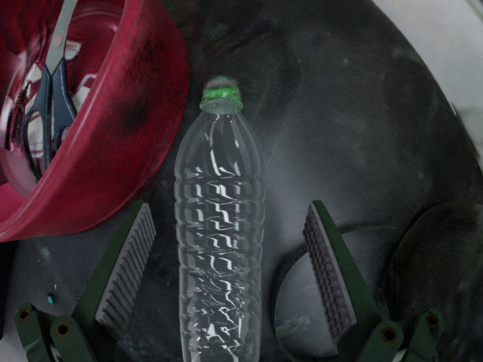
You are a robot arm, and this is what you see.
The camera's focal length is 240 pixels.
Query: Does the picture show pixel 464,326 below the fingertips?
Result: yes
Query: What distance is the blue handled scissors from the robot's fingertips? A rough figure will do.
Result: approximately 14 centimeters
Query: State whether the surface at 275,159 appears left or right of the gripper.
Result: right
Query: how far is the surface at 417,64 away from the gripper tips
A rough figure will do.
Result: approximately 27 centimeters
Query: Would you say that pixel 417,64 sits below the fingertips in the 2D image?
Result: no
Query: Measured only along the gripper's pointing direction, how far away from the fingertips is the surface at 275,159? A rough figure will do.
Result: approximately 7 centimeters
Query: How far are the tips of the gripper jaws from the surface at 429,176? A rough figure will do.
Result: approximately 21 centimeters
